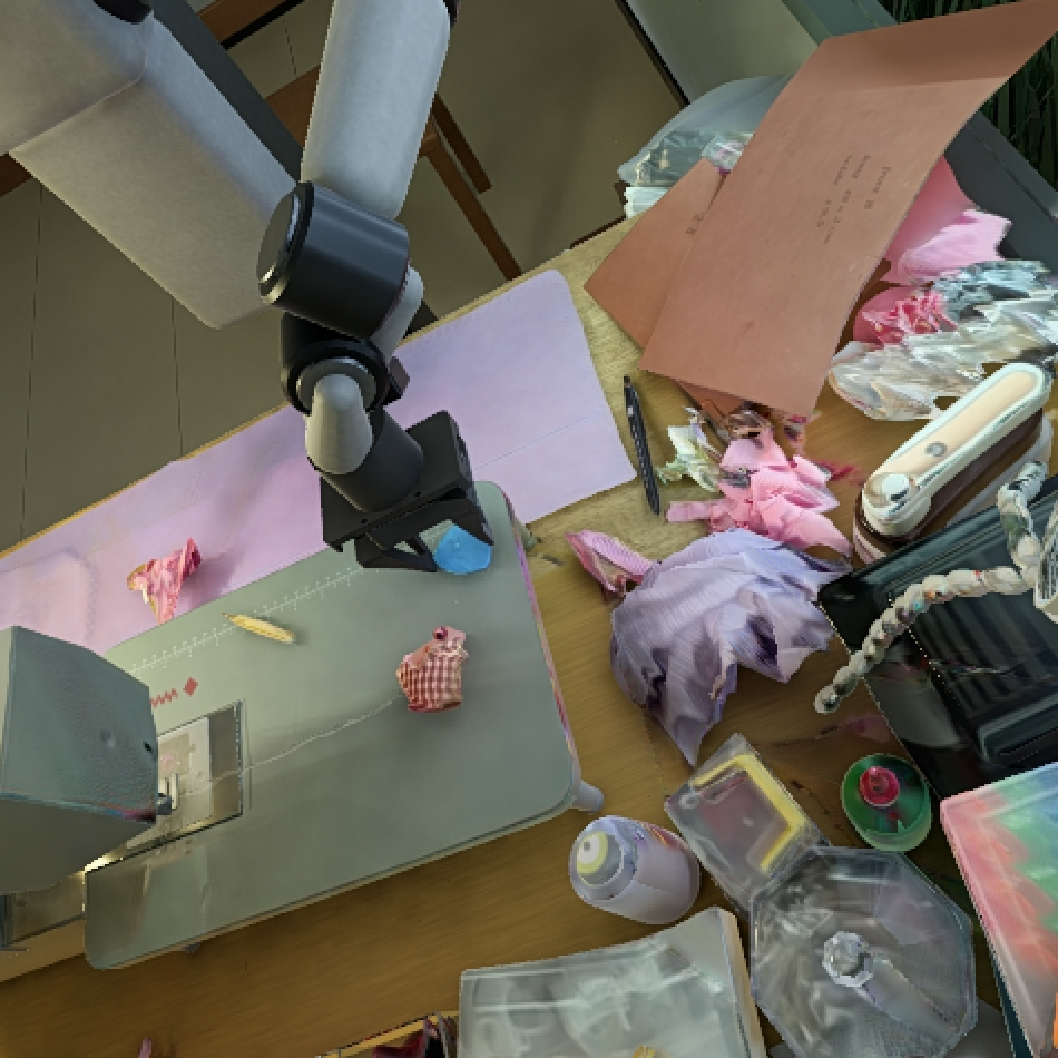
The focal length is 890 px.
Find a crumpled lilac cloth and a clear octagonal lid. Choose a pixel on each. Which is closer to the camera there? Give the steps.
Crumpled lilac cloth: at (702, 642), depth ≈ 60.5 cm
Clear octagonal lid: at (845, 936), depth ≈ 46.0 cm
Compare the depths: 46.0 < 60.5
Answer: clear octagonal lid
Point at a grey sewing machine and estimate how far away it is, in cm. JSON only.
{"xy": [52, 762], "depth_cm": 51.2}
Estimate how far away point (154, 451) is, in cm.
218.9
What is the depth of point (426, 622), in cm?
64.5
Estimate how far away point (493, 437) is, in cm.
80.9
